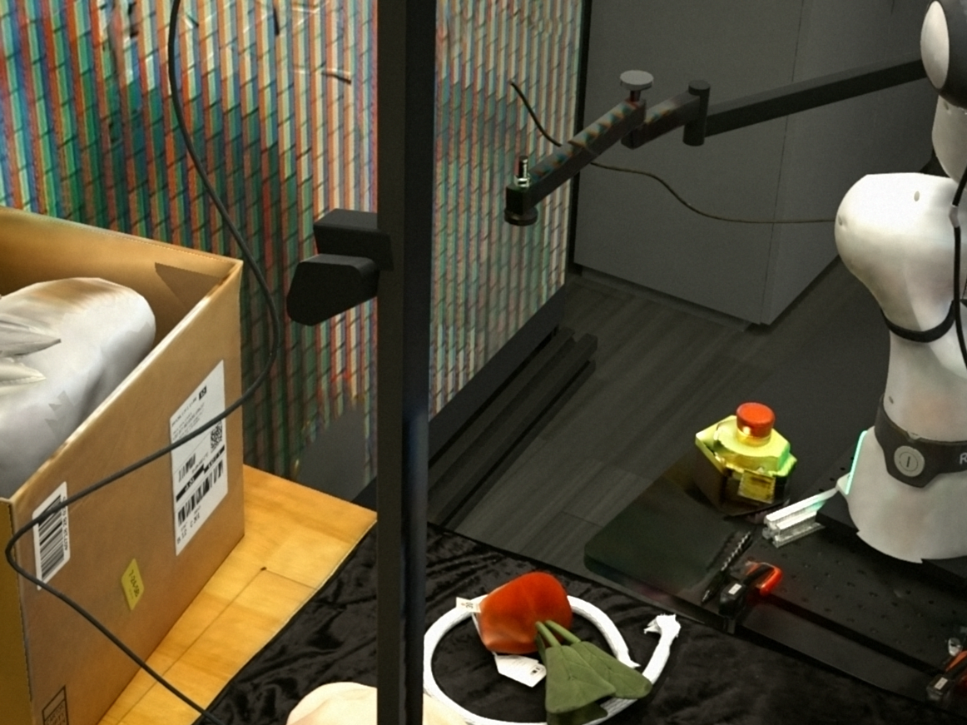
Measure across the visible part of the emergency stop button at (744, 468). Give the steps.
Physical span ≈ 10.9 cm
Opposite edges: (705, 495), (787, 441)
Apparent span = sqrt((787 - 705)^2 + (495 - 441)^2) = 98 px
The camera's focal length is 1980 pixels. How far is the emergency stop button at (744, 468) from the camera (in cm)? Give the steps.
Distance = focal length * physical span / apparent span = 1980 * 10.9 / 98 = 220.2 cm
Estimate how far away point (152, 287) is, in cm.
184.5
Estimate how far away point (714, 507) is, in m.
2.139
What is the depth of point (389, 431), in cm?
116.5
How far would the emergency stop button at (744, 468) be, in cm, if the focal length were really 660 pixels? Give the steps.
Distance = focal length * physical span / apparent span = 660 * 10.9 / 98 = 73.4 cm
